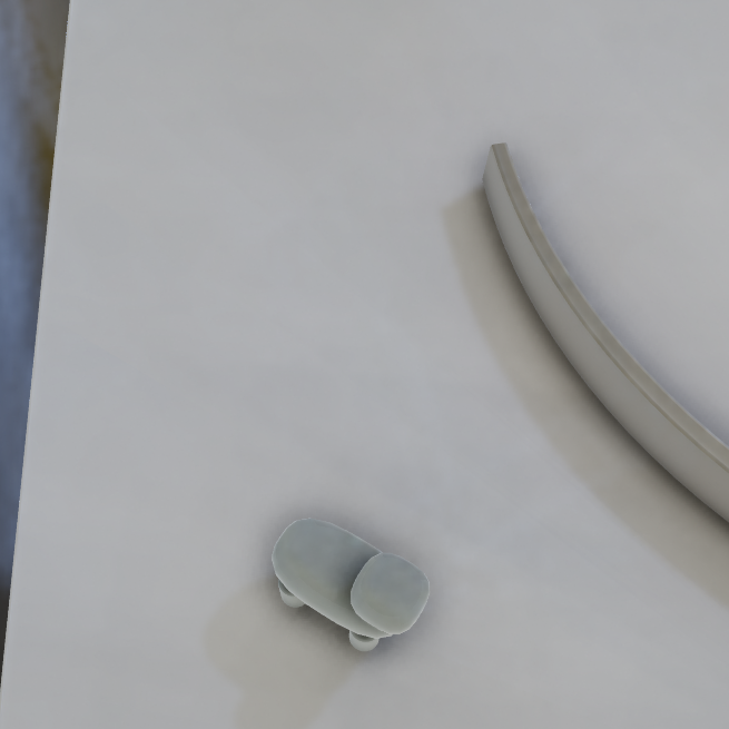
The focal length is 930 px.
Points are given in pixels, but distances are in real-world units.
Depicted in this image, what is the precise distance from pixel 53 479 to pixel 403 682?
0.399ft

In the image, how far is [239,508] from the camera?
0.909 ft

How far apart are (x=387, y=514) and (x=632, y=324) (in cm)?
10.2

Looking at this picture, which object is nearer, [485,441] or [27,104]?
[485,441]

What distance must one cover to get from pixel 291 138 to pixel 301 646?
0.597 feet

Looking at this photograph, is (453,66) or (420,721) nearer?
(420,721)

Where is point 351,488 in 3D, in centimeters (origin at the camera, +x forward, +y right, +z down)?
(28.1, -0.4, 3.7)

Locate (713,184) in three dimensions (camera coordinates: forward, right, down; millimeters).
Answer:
(336, 119, -61)

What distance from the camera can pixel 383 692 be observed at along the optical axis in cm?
25.3

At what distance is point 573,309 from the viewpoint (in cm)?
28.7

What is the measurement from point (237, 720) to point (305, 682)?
0.021 m

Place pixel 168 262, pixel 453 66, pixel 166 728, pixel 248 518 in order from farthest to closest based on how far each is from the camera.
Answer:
pixel 453 66
pixel 168 262
pixel 248 518
pixel 166 728

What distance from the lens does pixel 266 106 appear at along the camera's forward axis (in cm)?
35.0

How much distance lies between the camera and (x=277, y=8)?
1.222ft

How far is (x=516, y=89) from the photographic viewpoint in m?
0.354

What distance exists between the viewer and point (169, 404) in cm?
29.2

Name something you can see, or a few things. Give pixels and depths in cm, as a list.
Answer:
- little toy [333, 552]: 24.0 cm
- grey curved strip [676, 437]: 27.1 cm

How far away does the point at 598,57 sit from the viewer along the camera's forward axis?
362 millimetres
